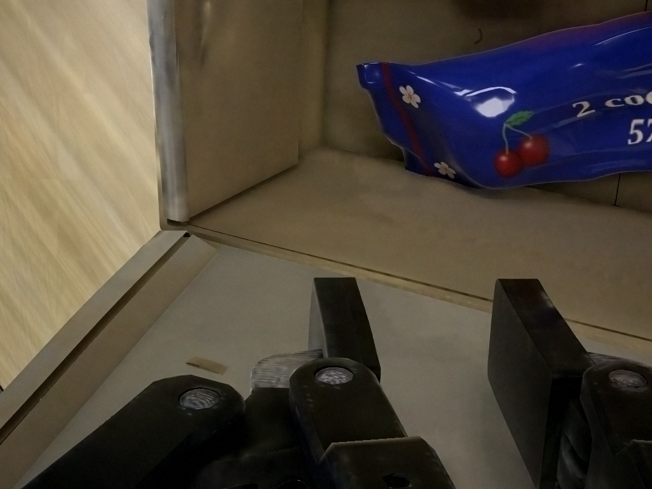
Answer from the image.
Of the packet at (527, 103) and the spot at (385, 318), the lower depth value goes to the spot at (385, 318).
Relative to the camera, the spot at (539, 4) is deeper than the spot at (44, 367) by 3.0 inches.
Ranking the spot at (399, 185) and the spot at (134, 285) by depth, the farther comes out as the spot at (399, 185).
